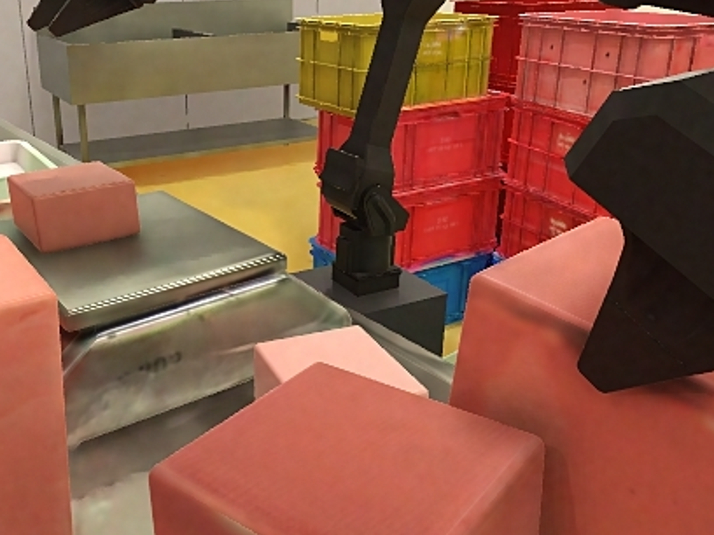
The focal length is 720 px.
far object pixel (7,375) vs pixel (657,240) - pixel (7,375)
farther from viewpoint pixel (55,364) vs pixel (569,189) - pixel (569,189)
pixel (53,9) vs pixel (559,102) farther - pixel (559,102)
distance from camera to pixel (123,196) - 59.5 centimetres
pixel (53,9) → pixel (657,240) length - 64.0 centimetres
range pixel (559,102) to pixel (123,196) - 164.5 centimetres
